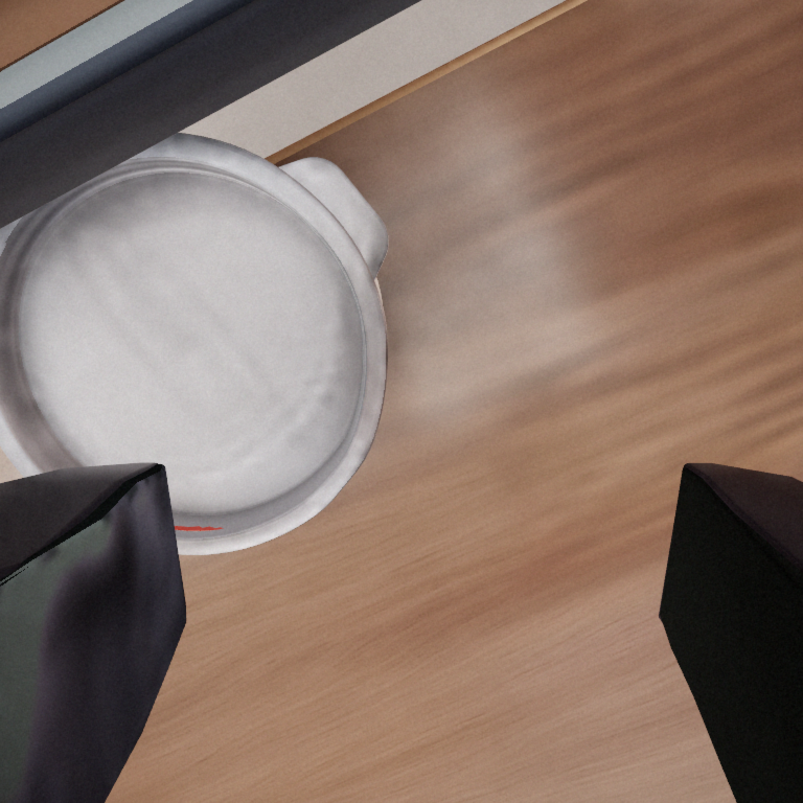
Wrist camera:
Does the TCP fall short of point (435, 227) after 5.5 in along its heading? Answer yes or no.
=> no
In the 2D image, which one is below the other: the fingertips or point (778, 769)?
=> point (778, 769)
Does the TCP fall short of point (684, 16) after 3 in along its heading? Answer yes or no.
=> yes
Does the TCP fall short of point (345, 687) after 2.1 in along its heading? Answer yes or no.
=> yes
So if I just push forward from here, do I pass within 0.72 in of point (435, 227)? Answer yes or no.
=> no
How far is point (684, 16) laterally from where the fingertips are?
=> right by 0.06 m
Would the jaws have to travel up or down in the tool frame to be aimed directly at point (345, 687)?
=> down
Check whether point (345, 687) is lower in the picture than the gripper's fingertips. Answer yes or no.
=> yes
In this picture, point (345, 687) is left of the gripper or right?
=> left
